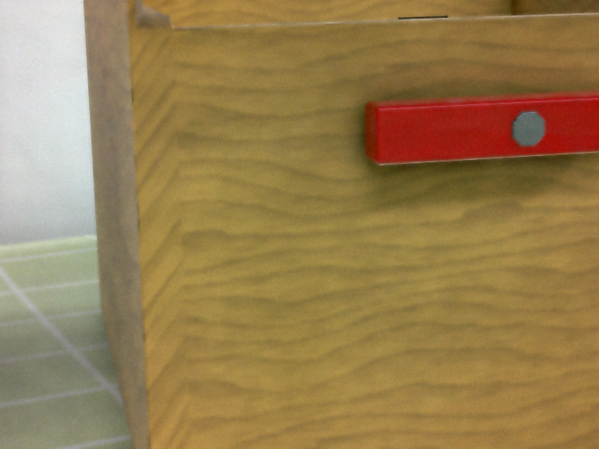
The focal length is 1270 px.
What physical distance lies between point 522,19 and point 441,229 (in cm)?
4.7

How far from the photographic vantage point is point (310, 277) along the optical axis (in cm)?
26.7

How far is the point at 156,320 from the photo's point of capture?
0.261 metres

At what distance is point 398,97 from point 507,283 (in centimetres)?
4.9

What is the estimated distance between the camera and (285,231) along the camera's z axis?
263 millimetres

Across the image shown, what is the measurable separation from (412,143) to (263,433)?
7.1cm

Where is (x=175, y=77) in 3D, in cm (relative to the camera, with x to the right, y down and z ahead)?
(-2.5, -2.9, 25.2)

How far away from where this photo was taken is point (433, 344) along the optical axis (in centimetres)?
27.6

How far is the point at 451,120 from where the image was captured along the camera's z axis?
0.254 meters

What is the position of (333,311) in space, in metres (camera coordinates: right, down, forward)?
(0.007, 0.019, 0.269)

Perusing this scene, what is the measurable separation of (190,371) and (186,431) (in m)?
0.013

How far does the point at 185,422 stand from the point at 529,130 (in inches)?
3.70

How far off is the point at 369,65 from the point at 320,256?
0.135 feet

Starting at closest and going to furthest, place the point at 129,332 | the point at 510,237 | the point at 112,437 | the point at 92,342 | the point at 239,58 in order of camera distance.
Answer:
the point at 239,58
the point at 510,237
the point at 129,332
the point at 112,437
the point at 92,342

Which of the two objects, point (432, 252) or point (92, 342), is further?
point (92, 342)

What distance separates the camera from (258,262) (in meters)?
0.263

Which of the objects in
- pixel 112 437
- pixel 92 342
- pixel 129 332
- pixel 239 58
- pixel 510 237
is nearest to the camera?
pixel 239 58

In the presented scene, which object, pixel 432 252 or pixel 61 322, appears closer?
pixel 432 252

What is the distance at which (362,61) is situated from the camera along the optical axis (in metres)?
0.259

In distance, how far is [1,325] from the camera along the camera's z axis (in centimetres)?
42.9

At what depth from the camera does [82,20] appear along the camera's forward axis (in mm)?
537

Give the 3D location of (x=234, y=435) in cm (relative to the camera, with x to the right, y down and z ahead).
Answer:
(-1.4, 4.5, 27.0)

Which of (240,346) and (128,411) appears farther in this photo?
(128,411)
